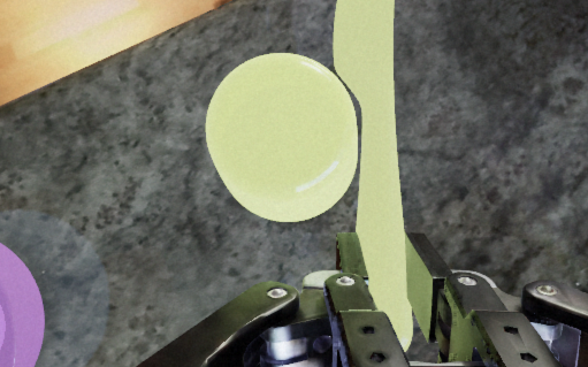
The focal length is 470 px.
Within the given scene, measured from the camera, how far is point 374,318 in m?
0.099

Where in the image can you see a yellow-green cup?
[256,139]

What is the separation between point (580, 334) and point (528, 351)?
0.126ft

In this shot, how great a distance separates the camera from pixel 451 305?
117mm

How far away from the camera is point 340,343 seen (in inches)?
3.74

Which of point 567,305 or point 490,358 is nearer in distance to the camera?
point 490,358

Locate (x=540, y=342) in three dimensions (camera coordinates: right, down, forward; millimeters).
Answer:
(48, 31, 90)

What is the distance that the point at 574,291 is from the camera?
0.117m

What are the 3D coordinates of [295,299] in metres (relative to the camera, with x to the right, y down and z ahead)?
(0.000, 0.029, 0.117)

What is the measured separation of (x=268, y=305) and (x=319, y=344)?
21mm

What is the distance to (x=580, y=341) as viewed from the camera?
114mm

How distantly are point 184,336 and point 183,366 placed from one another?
0.034 feet

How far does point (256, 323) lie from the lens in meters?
0.107

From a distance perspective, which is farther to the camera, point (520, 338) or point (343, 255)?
point (343, 255)

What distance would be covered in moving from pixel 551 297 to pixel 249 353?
3.00 inches

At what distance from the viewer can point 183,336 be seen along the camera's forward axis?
3.97 inches

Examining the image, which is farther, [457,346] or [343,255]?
[343,255]

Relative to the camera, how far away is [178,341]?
0.325 feet
